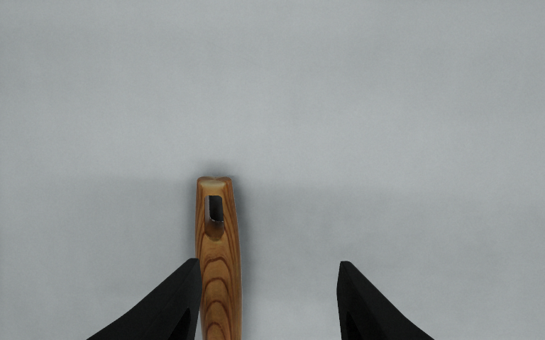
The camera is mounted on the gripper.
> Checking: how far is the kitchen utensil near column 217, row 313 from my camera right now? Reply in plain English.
The distance between the camera and the kitchen utensil near column 217, row 313 comes out to 6.6 in.
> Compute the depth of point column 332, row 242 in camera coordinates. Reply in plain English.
The distance between the lens and point column 332, row 242 is 6.8 in.
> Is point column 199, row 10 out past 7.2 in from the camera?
no
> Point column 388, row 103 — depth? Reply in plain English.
The camera sees point column 388, row 103 at a depth of 5.5 in.
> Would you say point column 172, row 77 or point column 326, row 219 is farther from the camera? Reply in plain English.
Looking at point column 172, row 77 and point column 326, row 219, the one further back is point column 326, row 219.
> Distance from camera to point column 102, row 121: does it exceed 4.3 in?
yes
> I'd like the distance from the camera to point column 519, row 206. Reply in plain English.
The distance from the camera to point column 519, row 206 is 6.3 in.
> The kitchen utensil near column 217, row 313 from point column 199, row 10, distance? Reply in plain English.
As the crow flies, the kitchen utensil near column 217, row 313 to point column 199, row 10 is 5.6 in.
